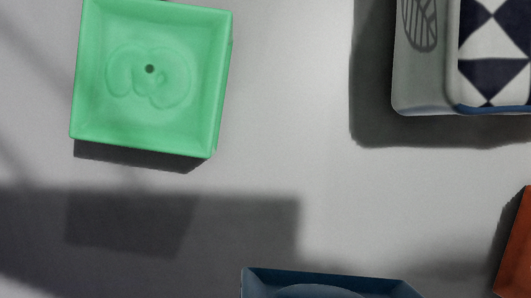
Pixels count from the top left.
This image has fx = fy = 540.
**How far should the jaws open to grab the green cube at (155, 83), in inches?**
2.2

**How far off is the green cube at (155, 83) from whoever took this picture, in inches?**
7.9

